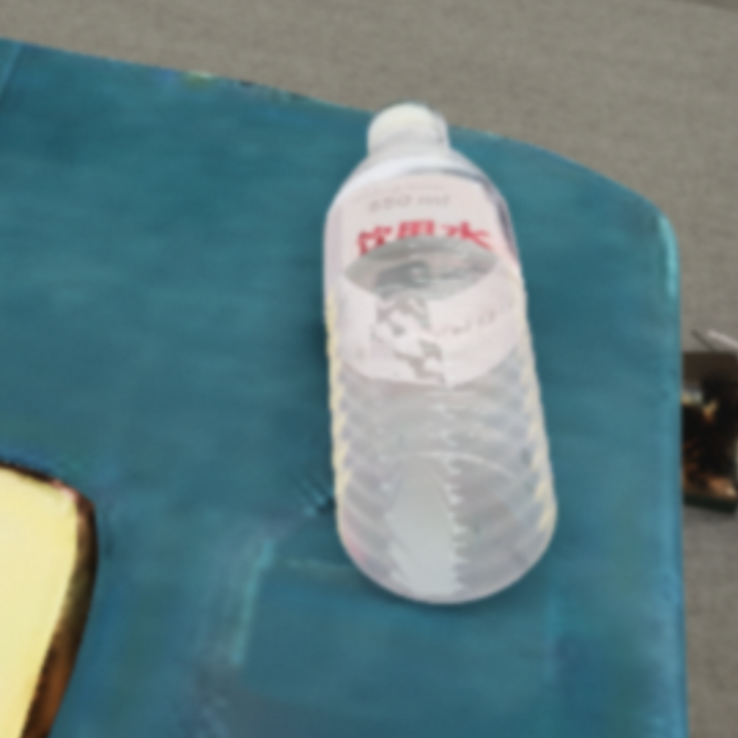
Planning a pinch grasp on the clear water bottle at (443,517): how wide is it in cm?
7.0
